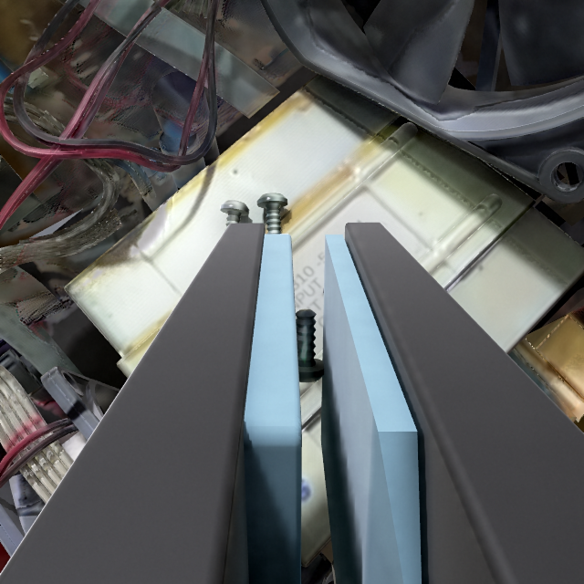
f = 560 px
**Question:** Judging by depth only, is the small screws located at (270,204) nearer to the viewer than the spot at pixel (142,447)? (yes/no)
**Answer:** No.

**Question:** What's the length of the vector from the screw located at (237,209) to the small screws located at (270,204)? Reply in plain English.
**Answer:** The distance of the screw located at (237,209) from the small screws located at (270,204) is about 0.6 centimetres.

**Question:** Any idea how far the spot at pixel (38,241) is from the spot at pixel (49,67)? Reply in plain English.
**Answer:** distance from the spot at pixel (38,241) to the spot at pixel (49,67) is roughly 4.8 centimetres

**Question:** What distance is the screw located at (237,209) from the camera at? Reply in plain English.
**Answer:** Looking through the camera, the screw located at (237,209) is about 9.8 centimetres away.

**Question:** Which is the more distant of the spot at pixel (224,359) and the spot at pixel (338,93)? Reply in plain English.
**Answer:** Of the spot at pixel (224,359) and the spot at pixel (338,93), the one farther from the camera is the spot at pixel (338,93).

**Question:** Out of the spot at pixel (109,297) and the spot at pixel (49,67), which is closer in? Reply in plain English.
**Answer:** The nearer to the camera, of the spot at pixel (109,297) and the spot at pixel (49,67), is the spot at pixel (109,297).

